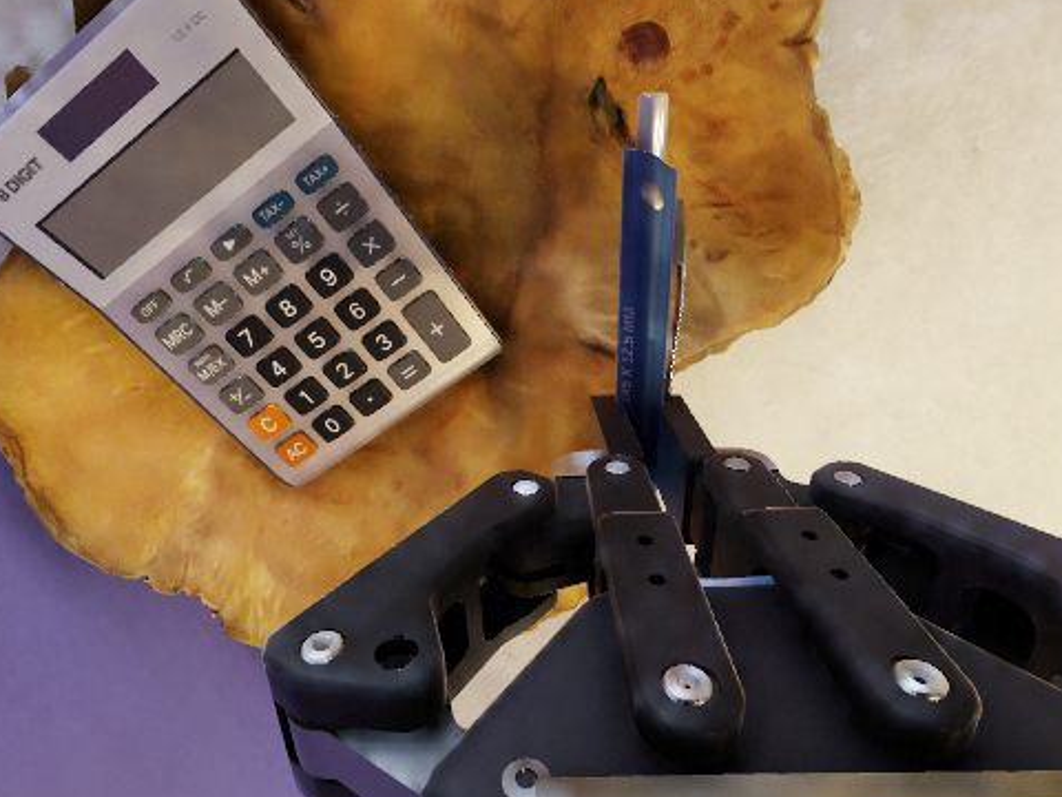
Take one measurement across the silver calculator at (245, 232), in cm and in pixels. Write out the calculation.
True span ≈ 10.1 cm
Endpoints: (130, 342), (349, 135)
Span in the image = √((349 − 130)² + (342 − 135)²) = 301 px
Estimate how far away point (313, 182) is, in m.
0.197
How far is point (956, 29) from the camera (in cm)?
20.5
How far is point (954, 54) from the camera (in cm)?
20.8
